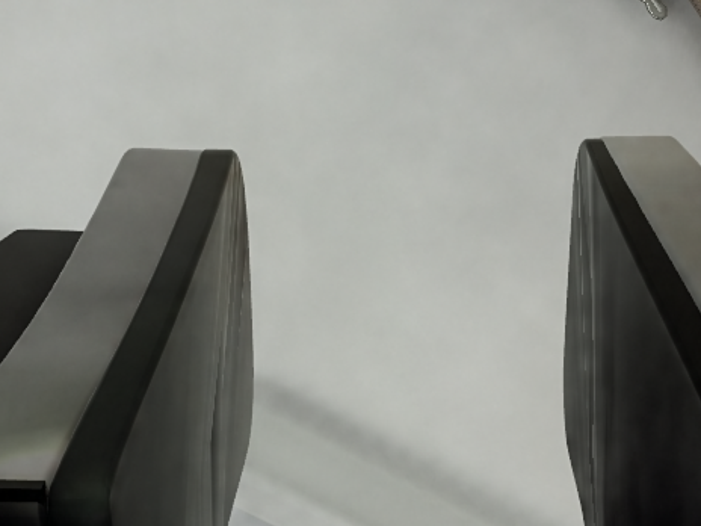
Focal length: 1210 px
the spot at (665, 176) distance from lens: 6.6 centimeters
estimated depth of the spot at (153, 46): 30.7 centimeters
estimated depth of the spot at (463, 135): 30.6 centimeters
camera depth of the spot at (461, 65): 30.0 centimeters
the spot at (588, 126) camera depth: 30.2 centimeters
lens-to-spot at (318, 505) distance: 31.5 centimeters
